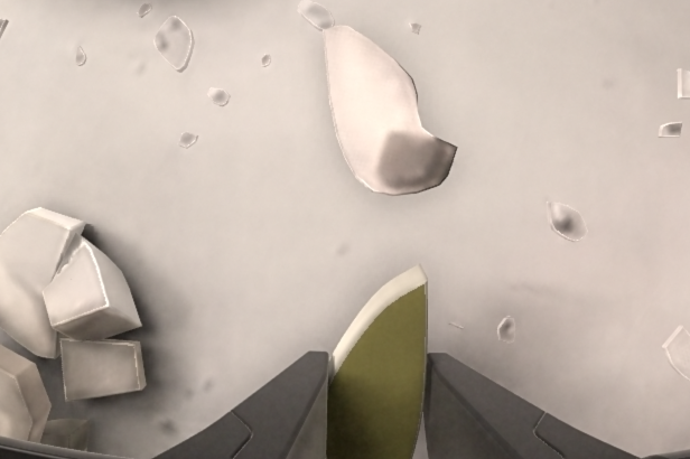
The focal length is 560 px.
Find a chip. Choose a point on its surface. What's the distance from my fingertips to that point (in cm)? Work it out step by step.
Where the fingertips would meet: at (372, 377), depth ≈ 10.8 cm
Chip: at (378, 140), depth ≈ 12.0 cm
Ahead = object depth - fingertip depth = 12.0 - 10.8 = 1.2 cm
Right of the fingertips ≈ 0.2 cm
Down from the fingertips ≈ -4.8 cm
Straight-line distance = √(ahead² + right² + down²) = √(1.2² + 0.2² + (-4.8)²) = 5.0 cm
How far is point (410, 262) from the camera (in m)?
0.125
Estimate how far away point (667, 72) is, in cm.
12.6
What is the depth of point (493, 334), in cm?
12.5
